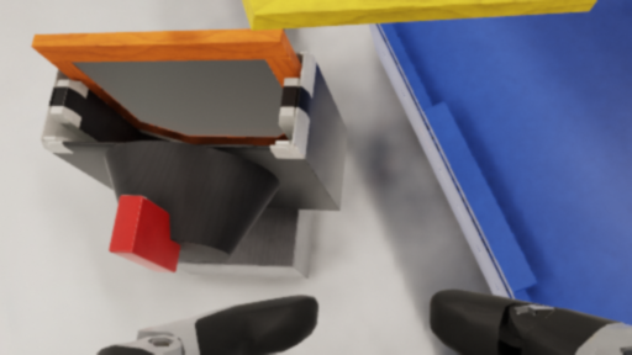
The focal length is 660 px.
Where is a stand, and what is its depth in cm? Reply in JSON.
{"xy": [278, 190], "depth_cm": 36.6}
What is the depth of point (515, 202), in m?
0.342
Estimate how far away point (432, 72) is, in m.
0.377
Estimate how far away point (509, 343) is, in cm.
12.9
